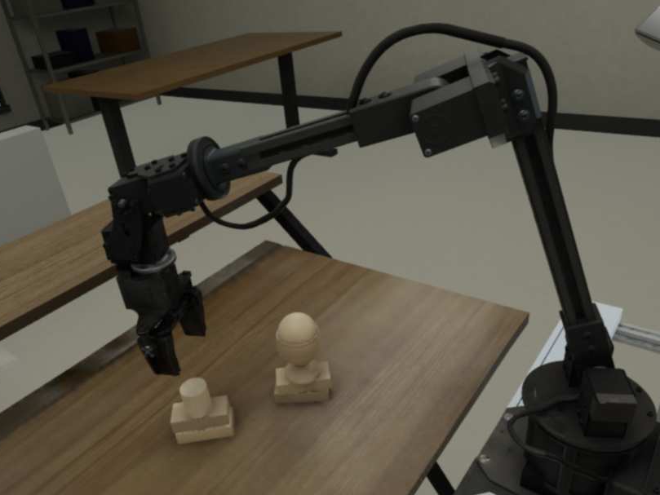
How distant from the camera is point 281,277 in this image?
84.8 centimetres

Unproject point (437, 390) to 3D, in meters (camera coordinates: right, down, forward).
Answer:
(0.120, 0.160, 0.605)

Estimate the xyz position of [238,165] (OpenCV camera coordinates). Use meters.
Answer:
(-0.068, -0.061, 0.403)

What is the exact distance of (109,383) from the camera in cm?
65.4

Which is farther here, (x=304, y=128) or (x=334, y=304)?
(x=334, y=304)

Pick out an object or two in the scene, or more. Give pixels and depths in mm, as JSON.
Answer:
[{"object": "light wooden egg cup", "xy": [300, 374], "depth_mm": 587}, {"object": "light wooden cylinder", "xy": [192, 392], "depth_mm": 541}]

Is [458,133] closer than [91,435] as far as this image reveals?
Yes

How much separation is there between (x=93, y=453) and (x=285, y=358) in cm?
23.0

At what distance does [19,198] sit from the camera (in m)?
2.055

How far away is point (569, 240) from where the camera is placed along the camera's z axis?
1.277 feet

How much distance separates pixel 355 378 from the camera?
2.070 ft

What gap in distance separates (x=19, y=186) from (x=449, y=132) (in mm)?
2149

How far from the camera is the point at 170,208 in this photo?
405 millimetres

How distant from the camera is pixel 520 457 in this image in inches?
20.74

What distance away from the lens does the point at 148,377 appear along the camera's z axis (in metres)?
0.659

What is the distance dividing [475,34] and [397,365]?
40.8 cm

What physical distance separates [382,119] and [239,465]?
1.205ft

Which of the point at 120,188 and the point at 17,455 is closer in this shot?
the point at 120,188
